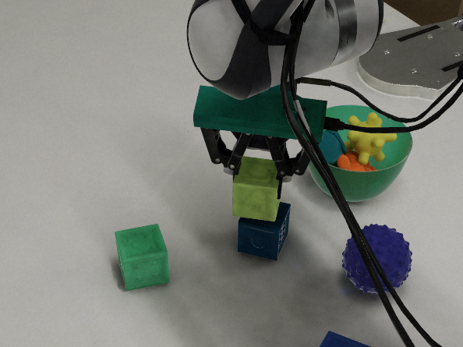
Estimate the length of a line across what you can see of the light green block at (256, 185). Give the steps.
True span ~ 7.5 cm
Endpoints: (253, 219), (260, 158)
Span in pixels = sqrt((260 - 253)**2 + (219 - 158)**2) = 61 px
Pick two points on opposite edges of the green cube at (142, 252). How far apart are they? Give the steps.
True span ~ 7.5 cm
Endpoints: (137, 227), (149, 286)
Span in pixels = sqrt((149 - 137)**2 + (286 - 227)**2) = 60 px
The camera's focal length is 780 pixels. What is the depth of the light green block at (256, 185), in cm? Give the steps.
Distance from the camera = focal length * true span / span in pixels = 780 * 7.5 / 61 = 95.9 cm
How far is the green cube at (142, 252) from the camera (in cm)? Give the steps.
Distance from the camera = focal length * true span / span in pixels = 780 * 7.5 / 60 = 97.5 cm
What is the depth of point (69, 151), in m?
1.15
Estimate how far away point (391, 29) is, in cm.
142.1
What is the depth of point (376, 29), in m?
0.70
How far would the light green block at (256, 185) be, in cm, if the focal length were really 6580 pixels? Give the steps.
Distance from the camera = focal length * true span / span in pixels = 6580 * 7.5 / 61 = 809.0 cm
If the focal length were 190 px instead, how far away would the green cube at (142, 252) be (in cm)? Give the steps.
Distance from the camera = focal length * true span / span in pixels = 190 * 7.5 / 60 = 23.8 cm
